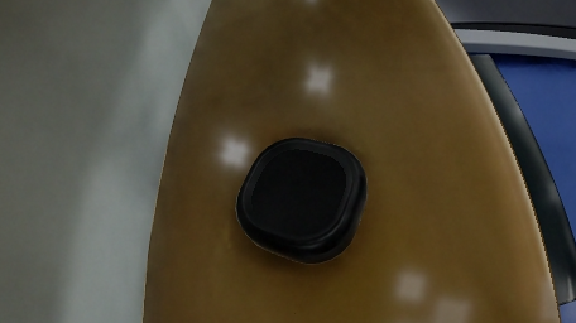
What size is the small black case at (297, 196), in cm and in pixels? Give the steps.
Actual size ≈ 5.4 cm
Edge pixels: (246, 177), (361, 220)
Apparent size = sqrt((361 - 246)^2 + (220 - 177)^2) = 123 px
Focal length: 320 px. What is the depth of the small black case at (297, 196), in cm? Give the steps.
Depth = focal length * actual size / apparent size = 320 * 5.4 / 123 = 14.0 cm
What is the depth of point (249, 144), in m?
0.182
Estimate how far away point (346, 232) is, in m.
0.127
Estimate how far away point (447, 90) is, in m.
0.174
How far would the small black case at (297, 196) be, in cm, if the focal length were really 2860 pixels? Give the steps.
Depth = focal length * actual size / apparent size = 2860 * 5.4 / 123 = 125.6 cm
